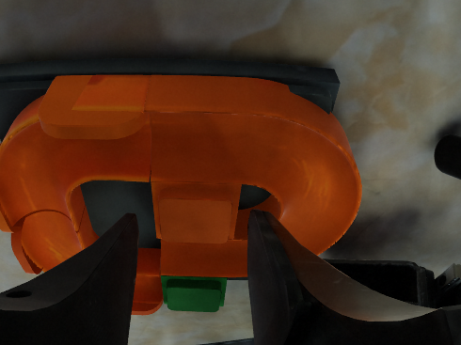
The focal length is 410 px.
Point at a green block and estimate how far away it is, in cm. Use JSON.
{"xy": [204, 294], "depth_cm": 19.4}
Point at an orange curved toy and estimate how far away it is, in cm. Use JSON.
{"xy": [197, 145], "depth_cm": 14.0}
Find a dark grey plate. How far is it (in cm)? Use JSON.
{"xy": [23, 84], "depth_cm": 13.0}
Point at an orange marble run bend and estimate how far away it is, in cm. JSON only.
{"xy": [89, 108], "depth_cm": 11.7}
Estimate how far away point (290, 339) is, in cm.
8.3
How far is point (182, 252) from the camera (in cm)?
19.0
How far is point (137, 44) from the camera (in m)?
0.13
